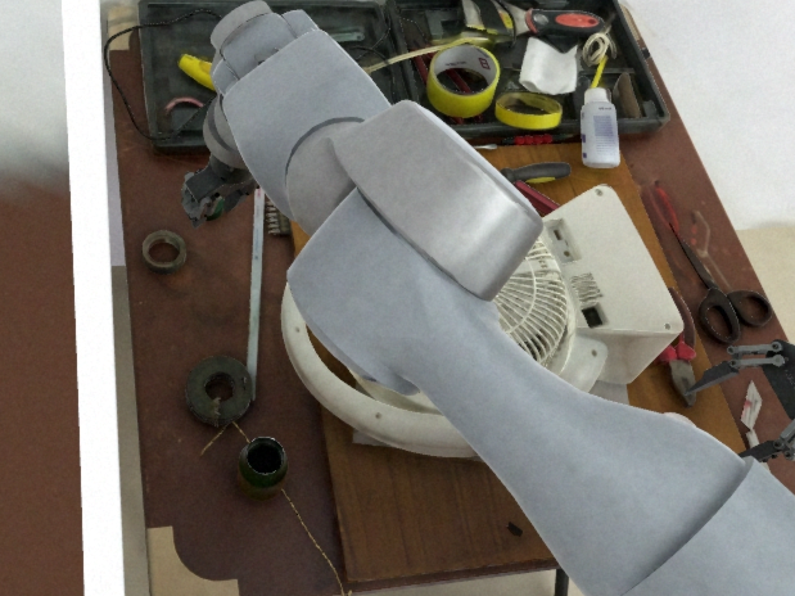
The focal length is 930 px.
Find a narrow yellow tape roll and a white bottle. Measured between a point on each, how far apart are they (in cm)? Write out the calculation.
Narrow yellow tape roll: pixel (518, 94), depth ~ 124.1 cm
White bottle: pixel (605, 153), depth ~ 116.2 cm
Offset in the image plane ~ 11.9 cm
Depth offset = 124.1 - 116.2 = 7.9 cm
Total distance = sqrt(offset in the image plane**2 + depth offset**2) = sqrt(11.9**2 + 7.9**2) = 14.3 cm
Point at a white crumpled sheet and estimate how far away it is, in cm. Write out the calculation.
Position in the image: (543, 67)
Opposite edges: (522, 63), (577, 72)
Size in the image = sqrt((577 - 522)**2 + (72 - 63)**2) = 56 px
Real size ~ 7.4 cm
Distance from the camera = focal length * real size / size in the image = 930 * 7.4 / 56 = 122.9 cm
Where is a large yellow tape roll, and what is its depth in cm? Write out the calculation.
Position in the image: (486, 71)
Opposite edges: (455, 115), (469, 45)
Size in the image = sqrt((469 - 455)**2 + (115 - 45)**2) = 71 px
Real size ~ 9.7 cm
Distance from the camera = focal length * real size / size in the image = 930 * 9.7 / 71 = 127.1 cm
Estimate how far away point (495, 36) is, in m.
1.316
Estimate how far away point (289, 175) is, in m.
0.536
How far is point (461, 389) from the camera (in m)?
0.393
